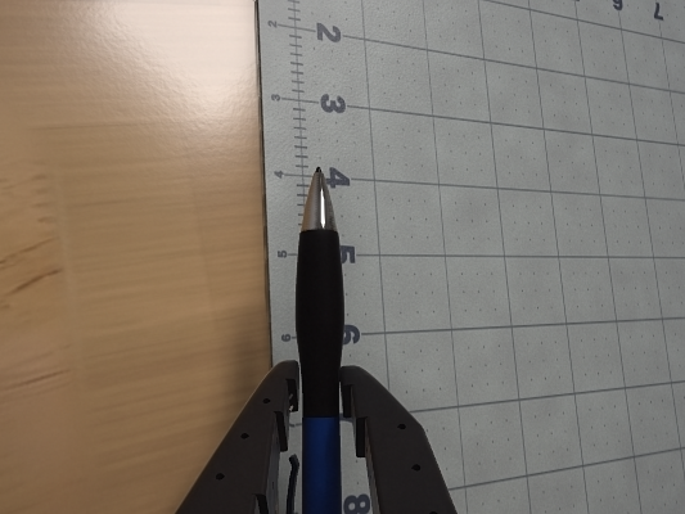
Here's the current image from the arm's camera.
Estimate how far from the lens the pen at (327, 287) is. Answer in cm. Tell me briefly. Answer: That's 13.6 cm.
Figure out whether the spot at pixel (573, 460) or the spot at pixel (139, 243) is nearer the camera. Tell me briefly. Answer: the spot at pixel (139, 243)
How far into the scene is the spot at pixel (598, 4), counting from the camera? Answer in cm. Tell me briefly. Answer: It's roughly 25.3 cm from the lens.
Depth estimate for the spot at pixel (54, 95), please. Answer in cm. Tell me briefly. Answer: Close to 16.1 cm.
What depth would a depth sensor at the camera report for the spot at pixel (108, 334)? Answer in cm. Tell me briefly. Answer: The spot at pixel (108, 334) sits about 15.7 cm away.
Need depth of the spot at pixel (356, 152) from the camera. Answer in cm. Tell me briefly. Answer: Roughly 19.3 cm from the viewpoint.
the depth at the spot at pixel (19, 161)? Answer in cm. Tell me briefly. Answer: I'd say 15.5 cm.
